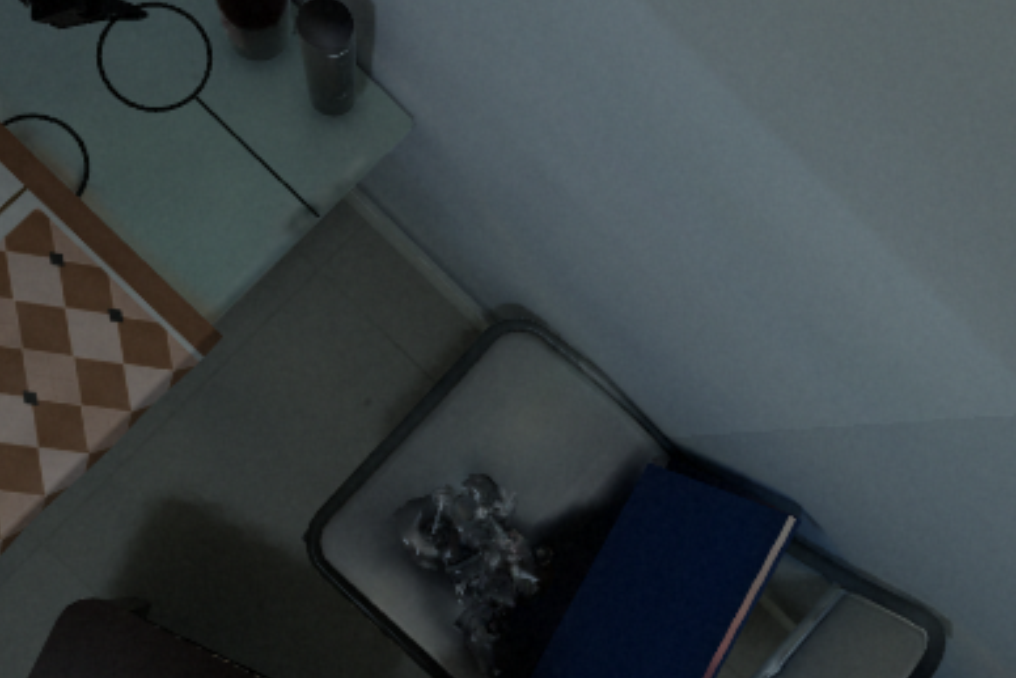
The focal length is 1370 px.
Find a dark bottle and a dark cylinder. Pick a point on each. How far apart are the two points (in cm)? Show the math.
Dark bottle: at (244, 19), depth ≈ 136.7 cm
Dark cylinder: at (318, 56), depth ≈ 126.9 cm
Difference across the image ≈ 10.5 cm
Depth difference = 136.7 - 126.9 = 9.8 cm
Straight-line distance = sqrt(difference across the image^2 + depth difference^2) = sqrt(10.5^2 + 9.8^2) = 14.4 cm
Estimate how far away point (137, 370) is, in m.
1.447
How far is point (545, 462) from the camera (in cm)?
180.4
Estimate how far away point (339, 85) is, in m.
1.375
